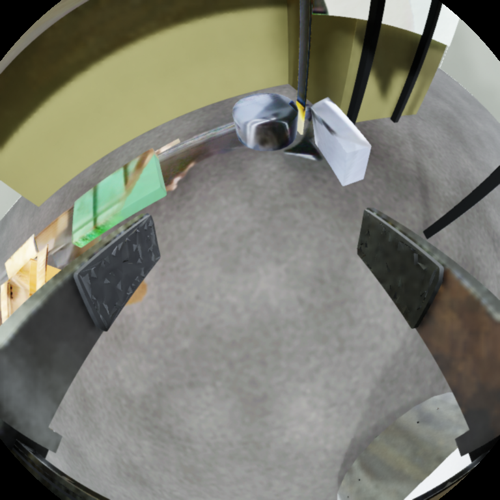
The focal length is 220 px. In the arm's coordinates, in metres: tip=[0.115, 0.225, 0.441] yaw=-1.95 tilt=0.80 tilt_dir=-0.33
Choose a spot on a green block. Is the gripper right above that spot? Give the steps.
Green block: at (131, 198)
Spot straight below the gripper: (270, 306)
Offset right in the image ~ -0.290 m
Offset up in the image ~ 0.205 m
Image right, in the arm's axes = (cos(yaw), sin(yaw)) = (cos(-1.95), sin(-1.95)) = (-0.370, -0.929)
Image up, in the arm's axes = (-sin(yaw), cos(yaw)) = (0.929, -0.370)
Move = offset right * image right + offset up * image up = -0.290 * (-0.370, -0.929) + 0.205 * (0.929, -0.370) = (0.298, 0.194) m
Target = tip + move = (0.115, 0.225) + (0.298, 0.194) = (0.413, 0.419) m
Length of the move = sqrt(0.298**2 + 0.194**2) = 0.356 m
Lined up (within 0.02 m)? 0.356 >= 0.02, so no
